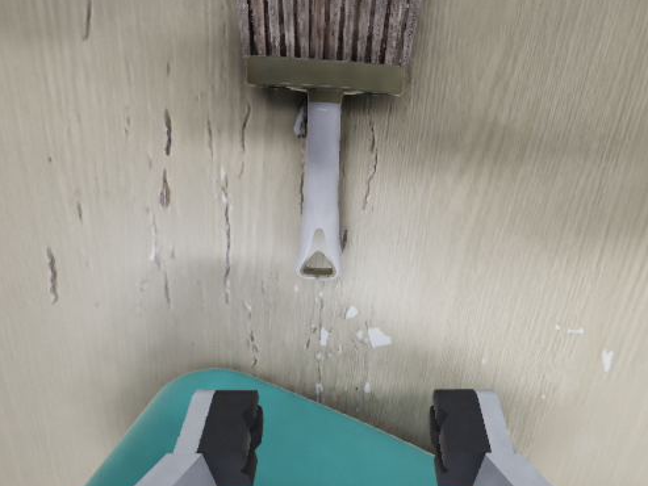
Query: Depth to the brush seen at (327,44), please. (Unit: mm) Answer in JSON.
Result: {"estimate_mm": 197}
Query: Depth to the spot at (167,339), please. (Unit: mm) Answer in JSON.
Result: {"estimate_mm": 273}
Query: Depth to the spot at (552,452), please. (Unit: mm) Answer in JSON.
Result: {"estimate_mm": 287}
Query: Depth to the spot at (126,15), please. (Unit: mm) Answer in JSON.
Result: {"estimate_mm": 215}
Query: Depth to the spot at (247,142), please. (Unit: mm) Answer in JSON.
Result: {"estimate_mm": 230}
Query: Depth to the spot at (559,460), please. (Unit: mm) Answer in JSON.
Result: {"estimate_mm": 289}
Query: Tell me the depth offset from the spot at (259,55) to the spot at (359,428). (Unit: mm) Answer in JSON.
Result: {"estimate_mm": 69}
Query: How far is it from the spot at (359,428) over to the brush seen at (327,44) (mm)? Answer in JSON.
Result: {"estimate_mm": 219}
